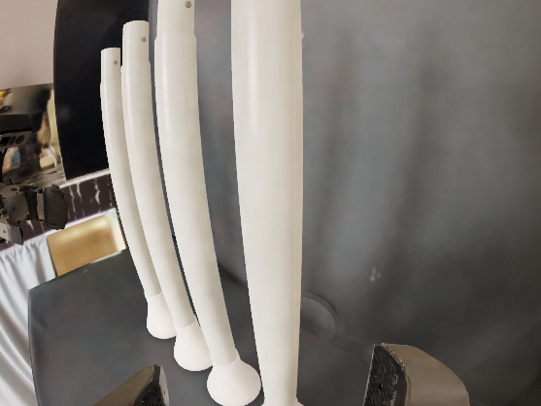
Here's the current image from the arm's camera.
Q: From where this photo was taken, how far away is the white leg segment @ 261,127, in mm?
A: Somewhere near 84mm.
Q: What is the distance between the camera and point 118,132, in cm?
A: It's 23.9cm away.
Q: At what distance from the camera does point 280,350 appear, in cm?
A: I'd say 12.6cm.
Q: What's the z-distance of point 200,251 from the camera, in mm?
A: 169mm.
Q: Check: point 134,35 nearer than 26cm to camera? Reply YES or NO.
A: YES
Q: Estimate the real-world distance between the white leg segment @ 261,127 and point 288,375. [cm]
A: They're about 15.1cm apart.
